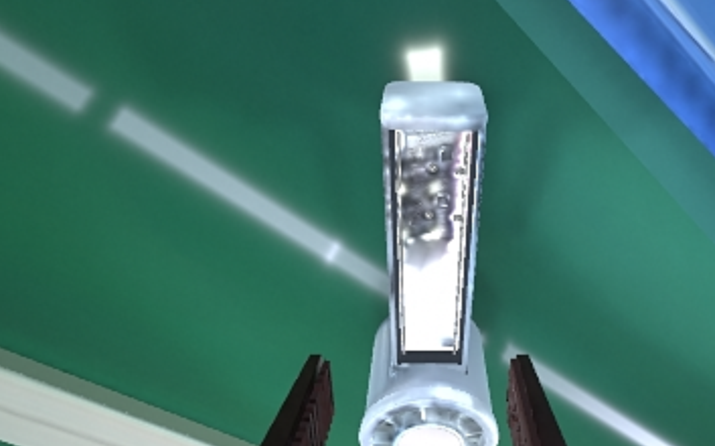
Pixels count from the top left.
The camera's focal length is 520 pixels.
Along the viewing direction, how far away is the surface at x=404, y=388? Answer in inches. around 7.4 in
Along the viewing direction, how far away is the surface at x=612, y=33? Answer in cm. around 9.2 cm
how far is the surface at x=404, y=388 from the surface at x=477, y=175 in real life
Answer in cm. around 8.6 cm
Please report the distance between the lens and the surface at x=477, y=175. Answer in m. around 0.151 m
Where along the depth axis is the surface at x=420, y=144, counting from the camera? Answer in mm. around 152 mm
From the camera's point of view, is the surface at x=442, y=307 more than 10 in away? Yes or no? no
